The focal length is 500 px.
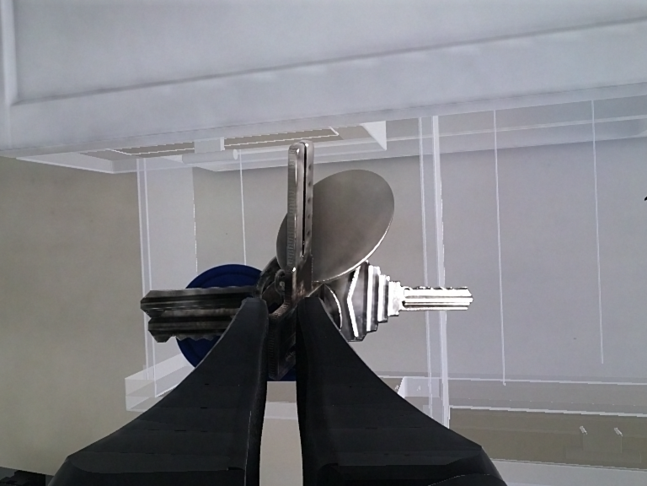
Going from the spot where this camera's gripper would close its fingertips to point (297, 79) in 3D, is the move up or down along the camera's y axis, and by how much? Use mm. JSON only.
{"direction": "up", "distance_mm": 81}

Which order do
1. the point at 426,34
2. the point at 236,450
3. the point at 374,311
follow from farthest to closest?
the point at 426,34
the point at 374,311
the point at 236,450

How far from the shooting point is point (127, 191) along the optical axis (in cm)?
47.5

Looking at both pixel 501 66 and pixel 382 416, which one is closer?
pixel 382 416

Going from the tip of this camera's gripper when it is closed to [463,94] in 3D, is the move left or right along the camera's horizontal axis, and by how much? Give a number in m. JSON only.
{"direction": "right", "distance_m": 0.058}

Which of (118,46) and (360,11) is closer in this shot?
(360,11)

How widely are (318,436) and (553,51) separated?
15.0 centimetres

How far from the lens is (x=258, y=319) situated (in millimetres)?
109

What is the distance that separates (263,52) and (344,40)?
0.03 m

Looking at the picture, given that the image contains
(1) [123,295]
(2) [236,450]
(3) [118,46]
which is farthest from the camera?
(1) [123,295]

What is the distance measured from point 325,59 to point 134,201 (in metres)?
0.34

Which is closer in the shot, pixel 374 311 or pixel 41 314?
pixel 374 311

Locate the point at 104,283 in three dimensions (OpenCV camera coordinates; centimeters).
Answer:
(-21.0, 3.9, 48.3)

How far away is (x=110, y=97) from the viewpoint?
0.20 metres

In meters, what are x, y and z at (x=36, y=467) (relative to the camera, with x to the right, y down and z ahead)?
(-0.289, 0.226, 0.508)

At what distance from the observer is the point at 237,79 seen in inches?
7.50

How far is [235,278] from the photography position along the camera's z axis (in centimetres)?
14.0

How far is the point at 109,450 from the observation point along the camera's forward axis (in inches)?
2.46

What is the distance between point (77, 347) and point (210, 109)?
1.275 feet

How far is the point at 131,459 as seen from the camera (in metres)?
0.06

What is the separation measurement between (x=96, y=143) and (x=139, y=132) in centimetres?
2.6

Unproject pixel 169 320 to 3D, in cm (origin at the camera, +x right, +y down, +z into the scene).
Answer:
(-4.0, 2.0, 13.2)

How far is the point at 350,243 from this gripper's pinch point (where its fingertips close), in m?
0.03

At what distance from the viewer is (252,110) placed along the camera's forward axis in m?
0.19

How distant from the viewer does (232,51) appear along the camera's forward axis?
19.4cm

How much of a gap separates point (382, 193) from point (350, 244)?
1.9 centimetres

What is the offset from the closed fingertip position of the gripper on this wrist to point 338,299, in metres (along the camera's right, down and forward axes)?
(0.015, -0.005, 0.017)
